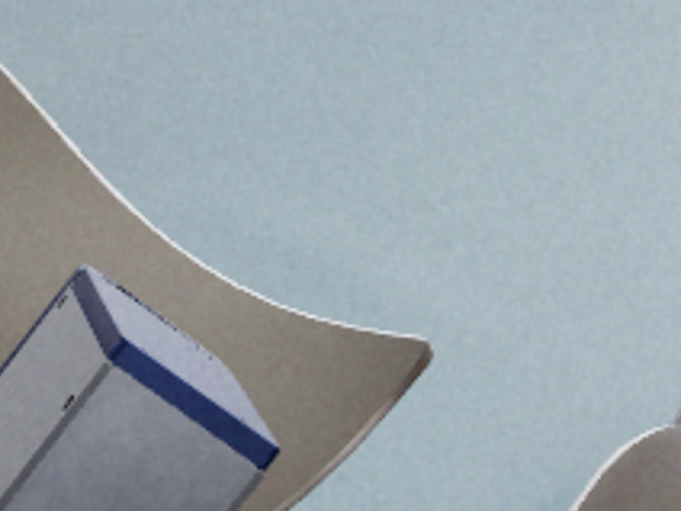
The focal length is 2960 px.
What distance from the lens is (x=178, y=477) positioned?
64.1 cm

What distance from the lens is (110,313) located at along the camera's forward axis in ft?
2.154

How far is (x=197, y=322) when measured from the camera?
0.913m

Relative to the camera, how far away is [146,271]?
3.061ft

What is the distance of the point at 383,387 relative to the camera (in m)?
0.867

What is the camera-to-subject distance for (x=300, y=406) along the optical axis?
873mm

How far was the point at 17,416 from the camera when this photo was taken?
2.191 ft

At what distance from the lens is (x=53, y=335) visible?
688mm
